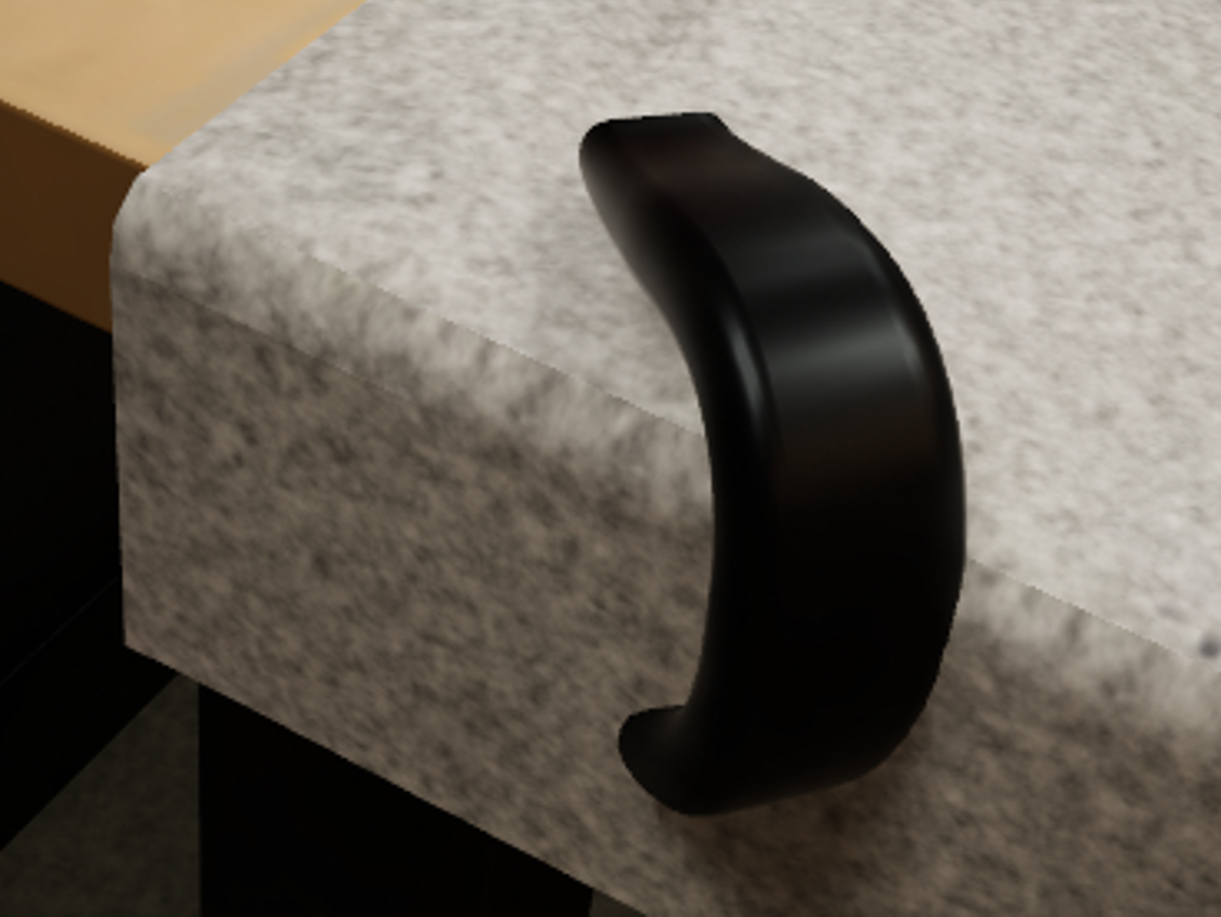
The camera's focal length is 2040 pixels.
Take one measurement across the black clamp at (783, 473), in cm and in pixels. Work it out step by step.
Actual size ≈ 6.4 cm
Edge pixels: (761, 152), (805, 794)
Size in the image = √((805 − 761)² + (794 − 152)²) = 644 px
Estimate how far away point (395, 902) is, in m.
0.306
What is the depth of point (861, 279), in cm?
19.0
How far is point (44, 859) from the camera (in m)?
0.992
